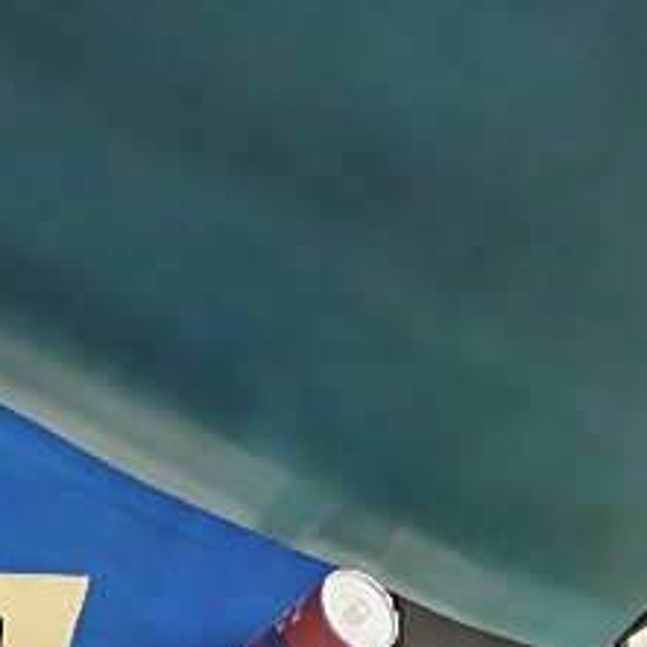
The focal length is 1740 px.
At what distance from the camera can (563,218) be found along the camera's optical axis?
97.3 centimetres

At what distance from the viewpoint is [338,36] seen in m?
0.91

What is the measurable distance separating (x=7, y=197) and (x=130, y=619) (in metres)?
0.26

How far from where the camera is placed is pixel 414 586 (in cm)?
113.0

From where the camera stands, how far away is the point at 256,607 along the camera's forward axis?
3.541 feet

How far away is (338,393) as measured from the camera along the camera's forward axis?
105.8 cm

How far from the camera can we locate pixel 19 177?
3.198ft

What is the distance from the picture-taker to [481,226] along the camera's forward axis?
0.98 metres

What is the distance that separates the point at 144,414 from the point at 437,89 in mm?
279

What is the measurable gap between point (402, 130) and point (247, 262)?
0.403ft

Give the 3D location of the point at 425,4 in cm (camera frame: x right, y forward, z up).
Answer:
(5.0, 89.2, 15.8)

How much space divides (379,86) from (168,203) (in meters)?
0.14

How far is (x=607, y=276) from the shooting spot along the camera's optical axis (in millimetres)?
998

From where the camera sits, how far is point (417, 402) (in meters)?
1.06

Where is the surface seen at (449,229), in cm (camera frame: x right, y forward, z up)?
(6.9, 98.4, 5.1)

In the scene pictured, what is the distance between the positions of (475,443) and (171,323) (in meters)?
0.20

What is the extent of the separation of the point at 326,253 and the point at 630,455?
0.24 meters

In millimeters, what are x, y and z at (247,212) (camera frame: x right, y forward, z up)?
(-43, 982, 62)
